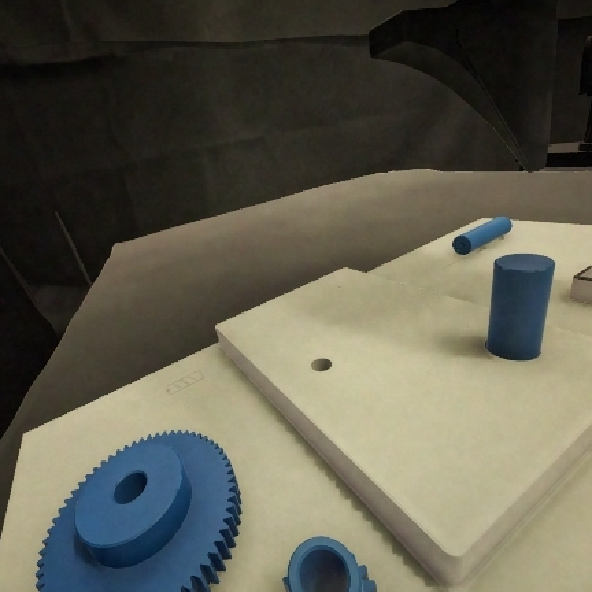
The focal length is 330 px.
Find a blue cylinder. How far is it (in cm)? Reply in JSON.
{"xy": [517, 330], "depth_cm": 11.5}
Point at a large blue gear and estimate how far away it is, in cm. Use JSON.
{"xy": [169, 544], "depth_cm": 9.3}
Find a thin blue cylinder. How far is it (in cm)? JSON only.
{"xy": [485, 229], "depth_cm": 23.9}
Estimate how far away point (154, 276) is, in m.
0.391
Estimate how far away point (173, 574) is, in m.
0.086
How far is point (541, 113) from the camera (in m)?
0.169
